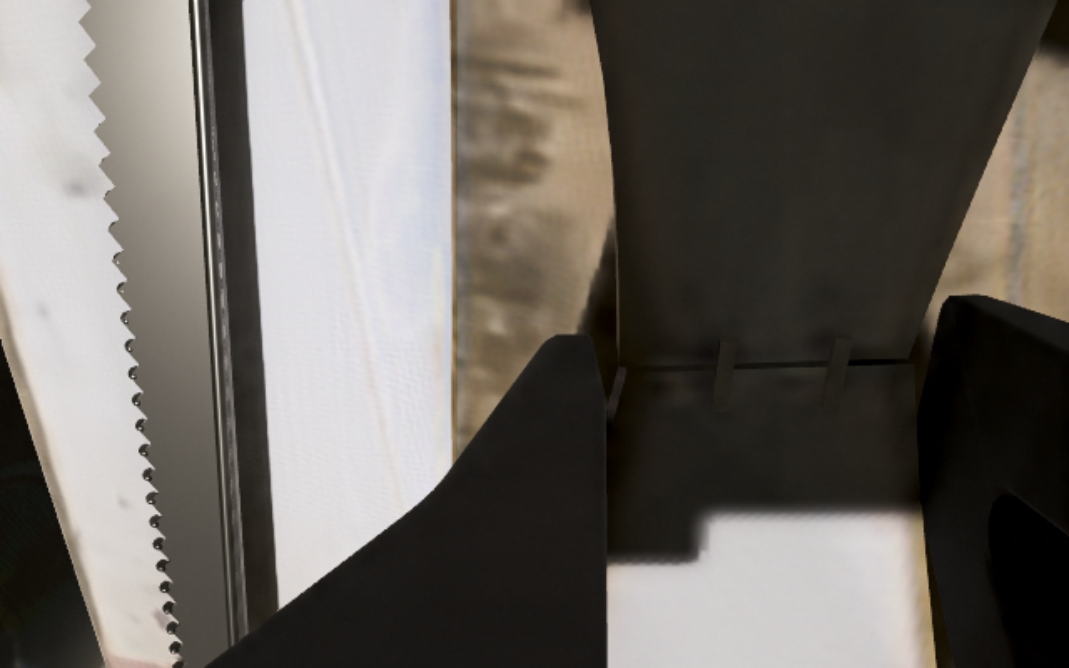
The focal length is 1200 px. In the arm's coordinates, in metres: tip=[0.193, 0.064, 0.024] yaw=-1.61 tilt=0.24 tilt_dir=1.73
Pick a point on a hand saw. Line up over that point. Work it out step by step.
Hand saw: pixel (137, 69)
Spot straight below the gripper: (798, 86)
Offset right in the image ~ -0.078 m
Offset up in the image ~ -0.005 m
Image right, in the arm's axes = (cos(yaw), sin(yaw)) = (cos(-1.61), sin(-1.61)) = (-0.039, -0.999)
Image up, in the arm's axes = (-sin(yaw), cos(yaw)) = (0.999, -0.039)
Move = offset right * image right + offset up * image up = -0.078 * (-0.039, -0.999) + (-0.005) * (0.999, -0.039) = (-0.002, 0.078) m
New position = tip + move = (0.193, 0.064) + (-0.002, 0.078) = (0.191, 0.142) m
Distance to move = sqrt((-0.002)**2 + 0.078**2) = 0.078 m
Lined up already (within 0.02 m)? 0.078 >= 0.02, so no
